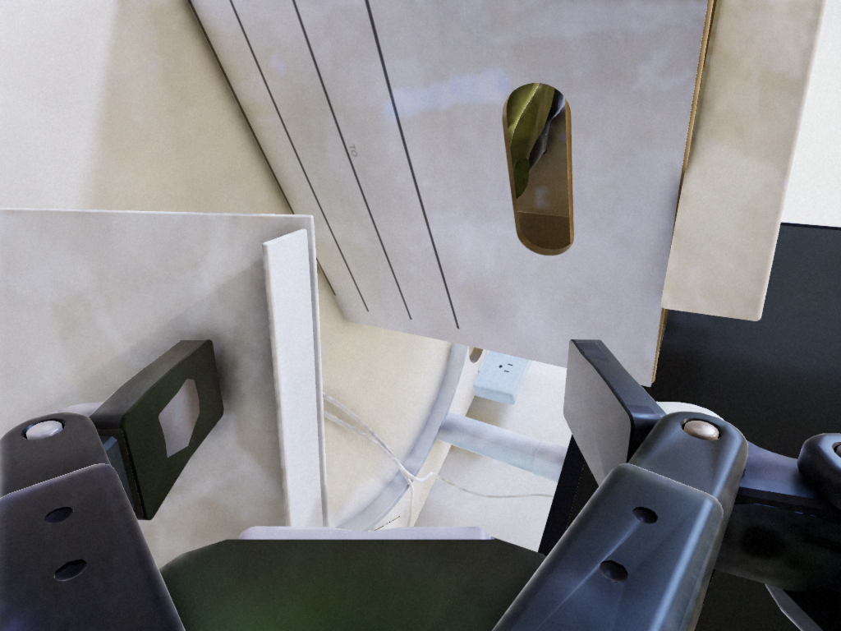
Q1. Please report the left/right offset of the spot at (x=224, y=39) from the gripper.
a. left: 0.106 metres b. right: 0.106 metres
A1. a. left: 0.106 metres

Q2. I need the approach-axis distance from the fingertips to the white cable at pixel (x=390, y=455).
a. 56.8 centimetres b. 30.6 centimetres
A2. b. 30.6 centimetres

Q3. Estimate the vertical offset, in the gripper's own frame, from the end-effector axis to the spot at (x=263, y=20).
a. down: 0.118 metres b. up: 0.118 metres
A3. b. up: 0.118 metres

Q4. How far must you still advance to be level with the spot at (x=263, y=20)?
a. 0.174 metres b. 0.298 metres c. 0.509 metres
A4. a. 0.174 metres

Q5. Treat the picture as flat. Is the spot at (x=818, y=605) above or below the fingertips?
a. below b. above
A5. a. below

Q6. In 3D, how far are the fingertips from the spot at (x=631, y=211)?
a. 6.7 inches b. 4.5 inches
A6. a. 6.7 inches

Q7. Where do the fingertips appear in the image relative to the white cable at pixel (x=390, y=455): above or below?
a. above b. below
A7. a. above

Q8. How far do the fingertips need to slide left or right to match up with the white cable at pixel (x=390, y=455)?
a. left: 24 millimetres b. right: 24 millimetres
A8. a. left: 24 millimetres

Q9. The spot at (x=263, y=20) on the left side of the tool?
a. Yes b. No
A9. a. Yes

